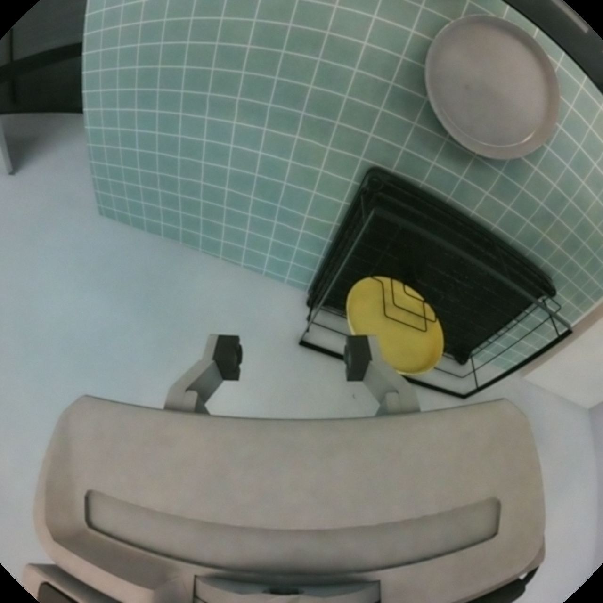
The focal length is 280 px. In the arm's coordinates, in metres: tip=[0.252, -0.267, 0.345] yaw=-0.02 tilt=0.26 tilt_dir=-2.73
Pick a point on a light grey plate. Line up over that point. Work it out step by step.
Light grey plate: pixel (473, 53)
Spot straight below the gripper: (351, 148)
Error right in the picture ≈ 0.139 m
Error up in the picture ≈ 0.169 m
Picture right, in the arm's axes = (cos(yaw), sin(yaw)) = (cos(-0.02), sin(-0.02)) = (1.000, -0.020)
Picture up, in the arm's axes = (-sin(yaw), cos(yaw)) = (0.020, 1.000)
Move = error right * picture right + error up * picture up = 0.139 * (1.000, -0.020) + 0.169 * (0.020, 1.000) = (0.142, 0.166) m
Goal = tip + move = (0.252, -0.267) + (0.142, 0.166) = (0.394, -0.101) m
Length of the move = sqrt(0.142^2 + 0.166^2) = 0.218 m
Lined up before the move (within 0.02 m)? 0.218 >= 0.02, so no
